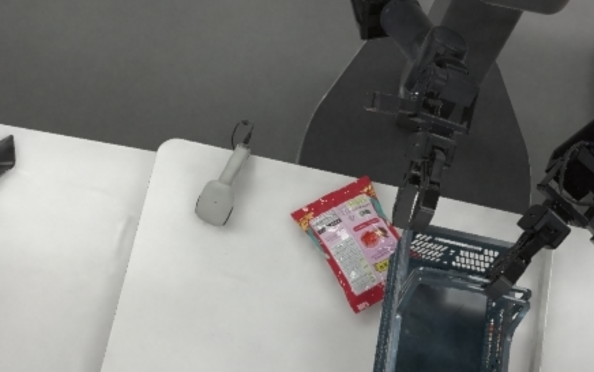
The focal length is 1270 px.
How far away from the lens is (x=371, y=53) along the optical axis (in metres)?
3.179

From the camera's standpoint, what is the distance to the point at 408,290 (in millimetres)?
2060

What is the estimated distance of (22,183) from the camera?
2465 millimetres

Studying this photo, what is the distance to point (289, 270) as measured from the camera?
2416 millimetres

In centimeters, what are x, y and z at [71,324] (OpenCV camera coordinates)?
(-42.0, 25.9, 235.9)

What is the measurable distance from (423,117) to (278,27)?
60.17 inches

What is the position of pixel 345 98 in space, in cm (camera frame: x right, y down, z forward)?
(11.9, -21.5, 311.9)

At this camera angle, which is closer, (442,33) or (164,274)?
(442,33)

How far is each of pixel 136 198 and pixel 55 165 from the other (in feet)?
0.569

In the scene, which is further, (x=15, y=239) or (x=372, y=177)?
(x=372, y=177)

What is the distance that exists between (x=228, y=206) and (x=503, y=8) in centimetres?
70.0

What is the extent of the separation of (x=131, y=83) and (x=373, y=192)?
3.730ft

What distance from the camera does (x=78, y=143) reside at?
2.517 metres

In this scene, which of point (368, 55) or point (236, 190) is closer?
point (236, 190)

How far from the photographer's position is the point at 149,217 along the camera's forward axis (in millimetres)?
2424

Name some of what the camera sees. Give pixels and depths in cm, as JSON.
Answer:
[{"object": "white divider strip", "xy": [540, 339], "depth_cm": 239.3}, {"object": "grey blue plastic crate", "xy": [432, 361], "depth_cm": 225.0}, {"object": "grey handheld barcode scanner", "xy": [213, 198], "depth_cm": 238.9}, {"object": "red snack bag", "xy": [333, 228], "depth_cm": 240.7}]

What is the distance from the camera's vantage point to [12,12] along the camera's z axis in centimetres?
344.3

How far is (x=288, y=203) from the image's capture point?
2.474 meters
